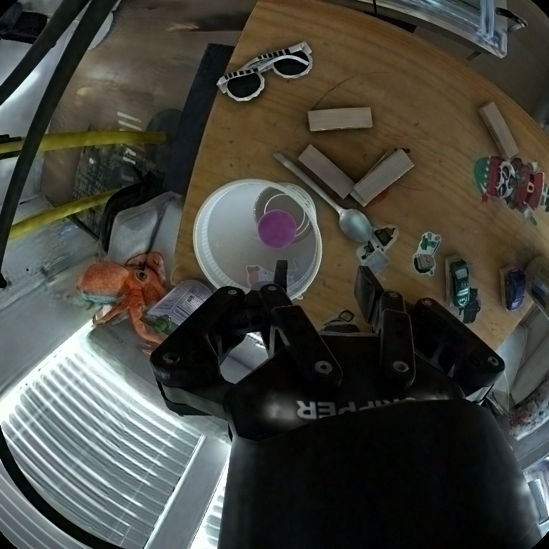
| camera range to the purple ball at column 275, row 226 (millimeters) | 299 |
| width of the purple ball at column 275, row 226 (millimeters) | 48 |
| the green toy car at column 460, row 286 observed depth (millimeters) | 286 |
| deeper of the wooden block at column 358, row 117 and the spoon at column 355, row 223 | spoon |
